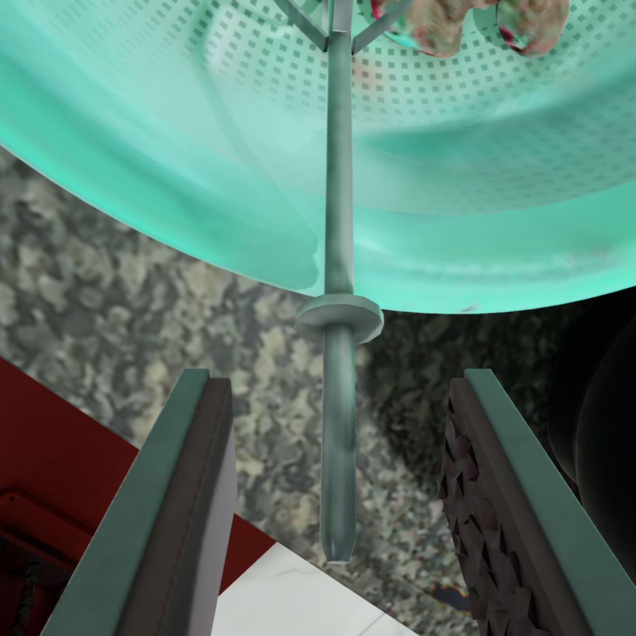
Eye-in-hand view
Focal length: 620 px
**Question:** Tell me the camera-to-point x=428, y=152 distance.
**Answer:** 177mm

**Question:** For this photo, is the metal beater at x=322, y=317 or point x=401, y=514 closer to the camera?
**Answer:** the metal beater at x=322, y=317

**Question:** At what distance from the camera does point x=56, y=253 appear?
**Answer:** 206mm

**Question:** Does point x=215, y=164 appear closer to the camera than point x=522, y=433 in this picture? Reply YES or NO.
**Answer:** NO

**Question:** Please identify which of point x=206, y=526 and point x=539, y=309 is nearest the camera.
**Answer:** point x=206, y=526

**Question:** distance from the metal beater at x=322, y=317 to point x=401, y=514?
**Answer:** 210mm

